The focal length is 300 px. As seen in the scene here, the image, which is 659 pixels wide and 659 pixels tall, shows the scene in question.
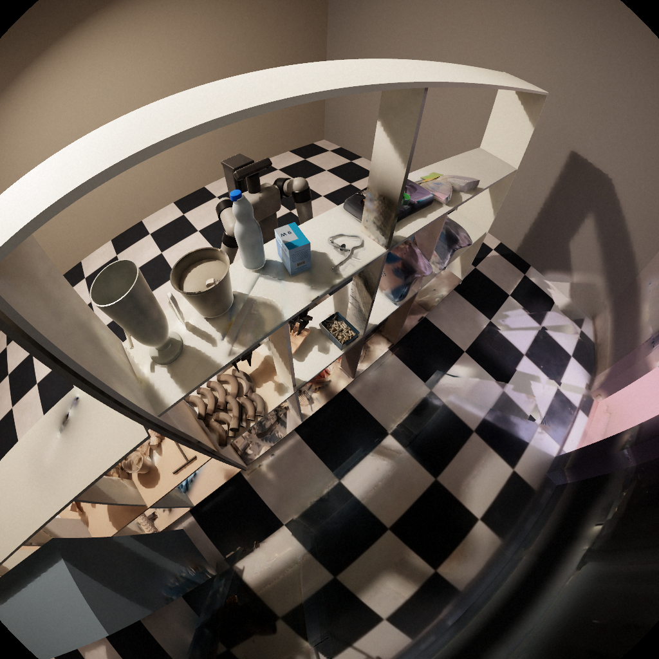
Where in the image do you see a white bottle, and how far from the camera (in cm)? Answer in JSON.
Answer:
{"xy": [244, 233], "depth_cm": 77.6}

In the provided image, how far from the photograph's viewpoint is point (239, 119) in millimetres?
332

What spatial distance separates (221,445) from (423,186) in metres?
1.387

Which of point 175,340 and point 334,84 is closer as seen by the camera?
point 334,84

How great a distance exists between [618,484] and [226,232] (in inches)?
93.70

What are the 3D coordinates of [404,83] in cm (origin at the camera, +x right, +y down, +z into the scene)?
(15.2, -50.0, 46.0)

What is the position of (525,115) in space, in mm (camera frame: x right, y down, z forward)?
(1133, -1237, 1181)

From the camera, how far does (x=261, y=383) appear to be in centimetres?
130.2

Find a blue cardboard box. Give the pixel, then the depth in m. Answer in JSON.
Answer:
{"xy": [297, 255], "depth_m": 0.840}

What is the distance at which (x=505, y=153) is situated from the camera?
145.0cm

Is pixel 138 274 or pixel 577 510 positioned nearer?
pixel 138 274

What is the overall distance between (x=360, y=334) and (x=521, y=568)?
1.732m

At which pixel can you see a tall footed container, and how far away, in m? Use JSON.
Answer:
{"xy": [130, 289], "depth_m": 0.501}

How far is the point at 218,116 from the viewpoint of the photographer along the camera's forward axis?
1.025 feet

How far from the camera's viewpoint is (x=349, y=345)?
4.643 feet

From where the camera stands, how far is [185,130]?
294 mm

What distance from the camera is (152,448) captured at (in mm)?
1086

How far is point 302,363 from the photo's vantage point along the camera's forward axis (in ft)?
4.465

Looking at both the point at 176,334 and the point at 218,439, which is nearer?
the point at 176,334

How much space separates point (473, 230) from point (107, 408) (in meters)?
2.273
